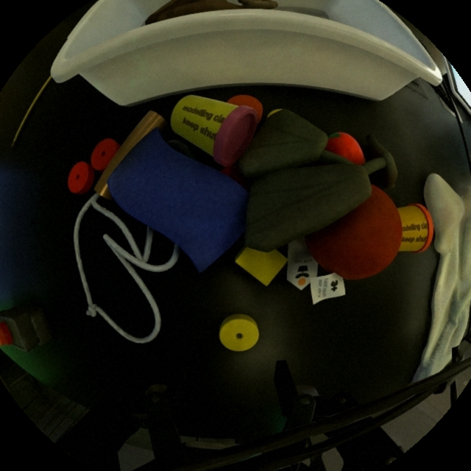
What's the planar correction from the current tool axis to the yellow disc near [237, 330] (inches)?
0.1 inches right; 0.7 inches up

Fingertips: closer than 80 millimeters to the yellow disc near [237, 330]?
yes

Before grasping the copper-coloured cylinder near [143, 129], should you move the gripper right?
no

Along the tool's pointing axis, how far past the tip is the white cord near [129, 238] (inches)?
1.3 inches

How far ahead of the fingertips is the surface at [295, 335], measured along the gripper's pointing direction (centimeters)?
4.3 centimeters

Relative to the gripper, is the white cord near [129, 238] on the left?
yes

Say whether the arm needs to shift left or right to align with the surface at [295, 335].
right

